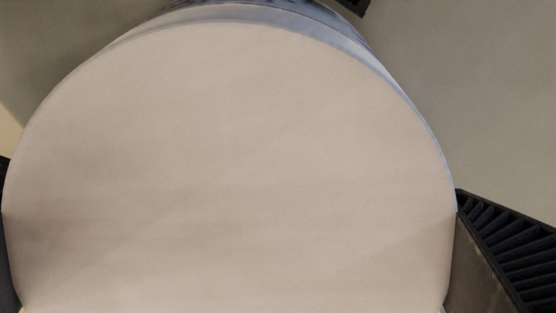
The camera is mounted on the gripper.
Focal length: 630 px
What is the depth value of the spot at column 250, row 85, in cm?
Maybe 12.6 centimeters.
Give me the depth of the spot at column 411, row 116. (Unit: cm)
I'd estimate 12.8 centimeters.
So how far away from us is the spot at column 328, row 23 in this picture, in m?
Estimated at 0.154 meters.
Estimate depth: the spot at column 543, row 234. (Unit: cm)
It's roughly 12.9 centimeters from the lens.
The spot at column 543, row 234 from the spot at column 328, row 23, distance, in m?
~0.069 meters
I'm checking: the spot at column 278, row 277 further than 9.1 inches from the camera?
No
